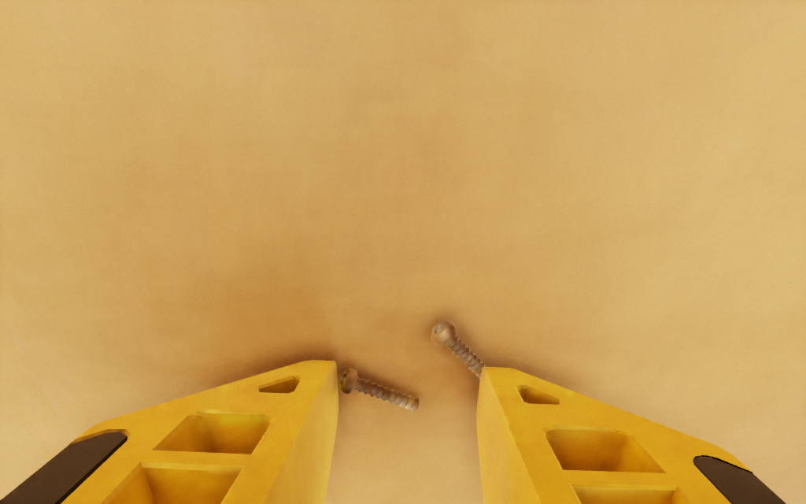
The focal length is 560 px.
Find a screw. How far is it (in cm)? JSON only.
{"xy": [361, 385], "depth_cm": 9.5}
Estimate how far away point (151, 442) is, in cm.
6.5
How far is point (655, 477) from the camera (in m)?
0.061
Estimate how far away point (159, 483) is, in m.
0.062
